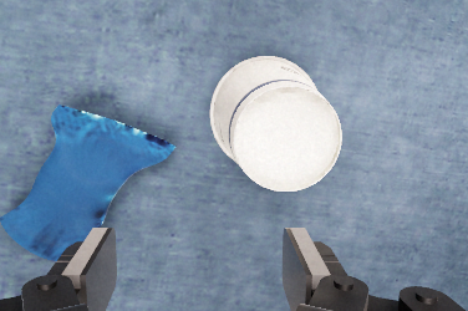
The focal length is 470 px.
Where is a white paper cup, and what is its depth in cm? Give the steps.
Location: (247, 100)
Edges: (236, 161), (314, 87)
Span in the image = √((314 − 236)² + (161 − 87)²) = 108 px
Actual span ≈ 5.3 cm
Depth = focal length × actual span / span in the image = 470 × 5.3 / 108 = 23.1 cm
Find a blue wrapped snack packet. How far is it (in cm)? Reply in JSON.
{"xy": [90, 162], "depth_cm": 29.3}
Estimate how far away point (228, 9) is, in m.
0.299
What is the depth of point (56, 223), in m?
0.308
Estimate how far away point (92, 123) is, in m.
0.288
